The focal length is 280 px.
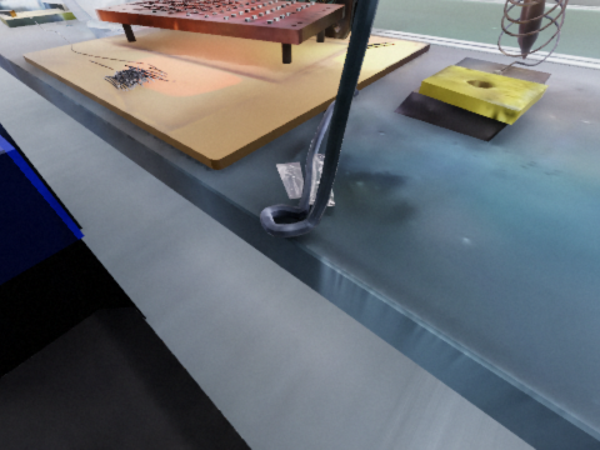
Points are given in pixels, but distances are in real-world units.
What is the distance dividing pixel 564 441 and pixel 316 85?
0.294 m

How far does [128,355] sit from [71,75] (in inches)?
21.94

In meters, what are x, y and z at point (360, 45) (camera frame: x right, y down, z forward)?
(0.021, -0.064, 0.102)

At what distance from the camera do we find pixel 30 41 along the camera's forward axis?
46.9 centimetres

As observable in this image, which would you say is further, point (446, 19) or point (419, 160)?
point (446, 19)

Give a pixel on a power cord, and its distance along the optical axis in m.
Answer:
[329, 173], 0.130 m

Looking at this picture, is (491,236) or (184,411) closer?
(491,236)

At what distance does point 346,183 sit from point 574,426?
143mm

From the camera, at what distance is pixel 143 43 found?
416 millimetres

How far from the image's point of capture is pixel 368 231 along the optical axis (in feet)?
0.514

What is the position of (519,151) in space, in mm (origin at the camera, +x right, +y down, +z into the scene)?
(160, -53, 214)

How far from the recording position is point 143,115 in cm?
24.0

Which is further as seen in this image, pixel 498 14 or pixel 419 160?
pixel 498 14

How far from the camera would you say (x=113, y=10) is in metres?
0.380

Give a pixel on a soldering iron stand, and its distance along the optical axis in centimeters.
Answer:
[465,120], 22.9 centimeters

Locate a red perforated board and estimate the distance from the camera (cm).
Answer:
[188, 13], 34.8 cm

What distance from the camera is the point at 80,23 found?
577 millimetres

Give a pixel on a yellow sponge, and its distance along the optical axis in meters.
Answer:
[495, 101], 0.210 meters

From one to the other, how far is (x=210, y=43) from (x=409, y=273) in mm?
439

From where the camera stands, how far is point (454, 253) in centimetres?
14.7

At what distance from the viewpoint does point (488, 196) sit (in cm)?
17.8
